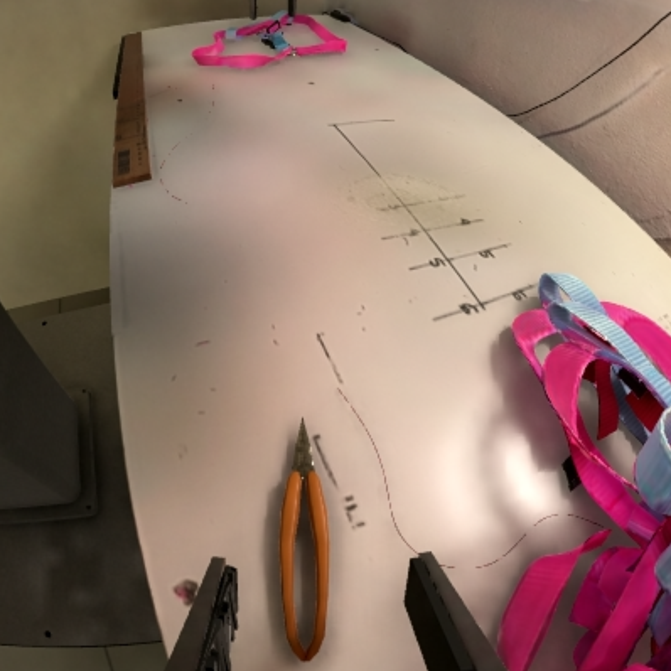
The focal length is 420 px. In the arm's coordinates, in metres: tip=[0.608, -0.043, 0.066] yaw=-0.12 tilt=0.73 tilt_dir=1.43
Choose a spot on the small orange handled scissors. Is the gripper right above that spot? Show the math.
Small orange handled scissors: pixel (290, 504)
Where the gripper would land: (314, 590)
Error right in the image ~ -0.009 m
Error up in the image ~ 0.035 m
Image right, in the arm's axes = (cos(yaw), sin(yaw)) = (cos(-0.12), sin(-0.12)) = (0.993, -0.120)
Image up, in the arm's axes = (-sin(yaw), cos(yaw)) = (0.120, 0.993)
Move = error right * image right + error up * image up = -0.009 * (0.993, -0.120) + 0.035 * (0.120, 0.993) = (-0.005, 0.036) m
New position = tip + move = (0.608, -0.043) + (-0.005, 0.036) = (0.603, -0.007) m
Length of the move = sqrt((-0.005)**2 + 0.036**2) = 0.036 m
Lined up (within 0.02 m)? 0.036 >= 0.02, so no
